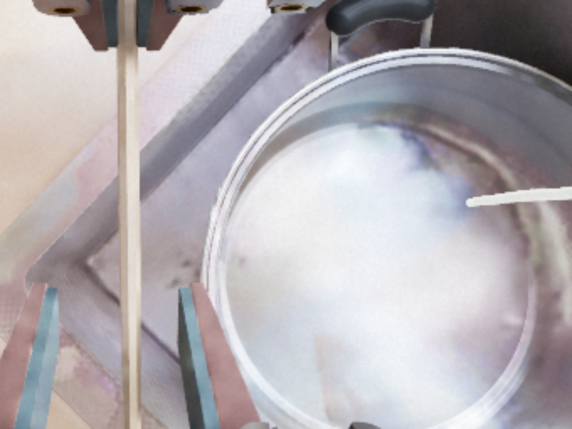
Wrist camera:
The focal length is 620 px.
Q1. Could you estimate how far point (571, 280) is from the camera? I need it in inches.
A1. It's roughly 22.5 inches from the lens.

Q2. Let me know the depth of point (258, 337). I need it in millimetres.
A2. Depth: 523 millimetres.

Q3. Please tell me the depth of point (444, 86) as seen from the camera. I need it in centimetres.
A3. Its depth is about 49.9 centimetres.

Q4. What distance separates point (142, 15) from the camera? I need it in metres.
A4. Depth: 0.135 metres.

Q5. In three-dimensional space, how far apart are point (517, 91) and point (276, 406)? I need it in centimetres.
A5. I'd say 29.5 centimetres.

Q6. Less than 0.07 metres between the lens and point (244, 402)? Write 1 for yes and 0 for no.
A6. 0

